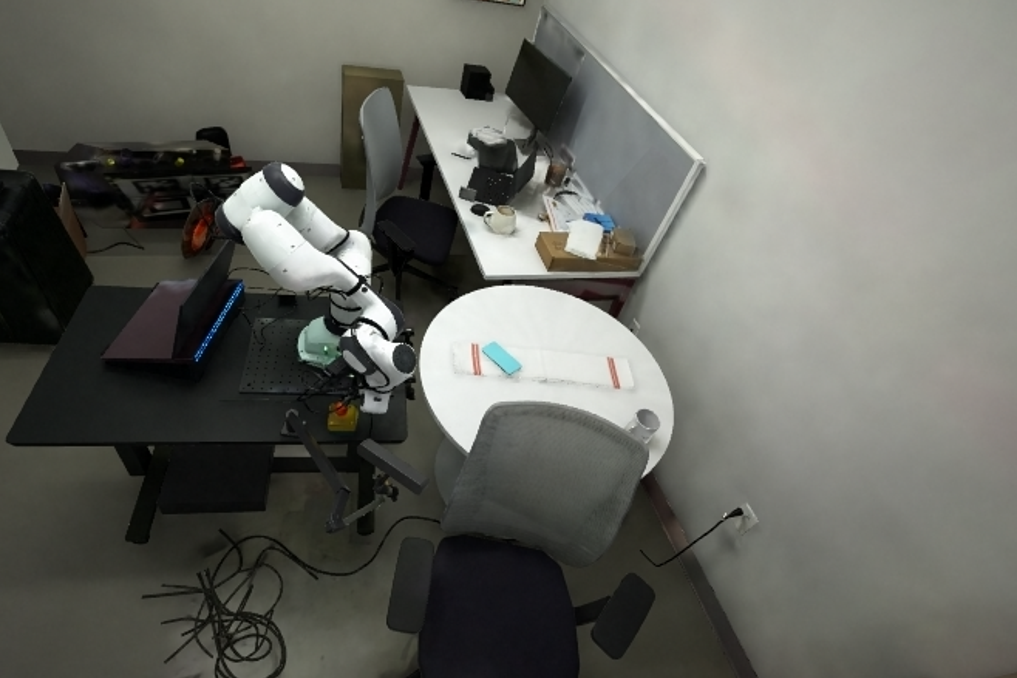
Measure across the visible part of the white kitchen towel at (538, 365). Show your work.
Real size ≈ 65.8 cm
Edges: (452, 357), (631, 374)
Apparent size = √((631 − 452)² + (374 − 357)²) = 180 px
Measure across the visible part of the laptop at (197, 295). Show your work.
Real size ≈ 40.7 cm
Edges: (146, 362), (234, 250)
Apparent size = √((234 − 146)² + (362 − 250)²) = 142 px
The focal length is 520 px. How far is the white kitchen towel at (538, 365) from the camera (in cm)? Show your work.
Depth = focal length × real size / apparent size = 520 × 65.8 / 180 = 190.1 cm
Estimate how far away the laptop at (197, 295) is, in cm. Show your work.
Depth = focal length × real size / apparent size = 520 × 40.7 / 142 = 149.0 cm
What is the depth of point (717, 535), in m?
2.045
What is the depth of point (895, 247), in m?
1.389
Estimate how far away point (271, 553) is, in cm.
196.1
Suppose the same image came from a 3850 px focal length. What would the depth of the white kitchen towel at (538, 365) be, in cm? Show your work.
Depth = focal length × real size / apparent size = 3850 × 65.8 / 180 = 1407.4 cm
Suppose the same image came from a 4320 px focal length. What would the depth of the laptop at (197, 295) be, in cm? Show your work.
Depth = focal length × real size / apparent size = 4320 × 40.7 / 142 = 1238.2 cm
